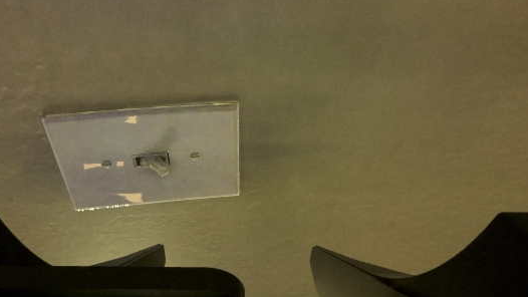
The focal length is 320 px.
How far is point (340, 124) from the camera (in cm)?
23.0
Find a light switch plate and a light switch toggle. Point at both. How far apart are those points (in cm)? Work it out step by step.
Light switch plate: pixel (194, 166), depth: about 23.0 cm
Light switch toggle: pixel (161, 165), depth: about 21.4 cm
Offset in the image plane: about 2.0 cm
Depth offset = 23.0 - 21.4 = 1.6 cm
Distance = sqrt(offset in the image plane^2 + depth offset^2) = sqrt(2.0^2 + 1.6^2) = 2.6 cm
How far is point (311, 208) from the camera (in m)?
0.271
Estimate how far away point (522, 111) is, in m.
0.244
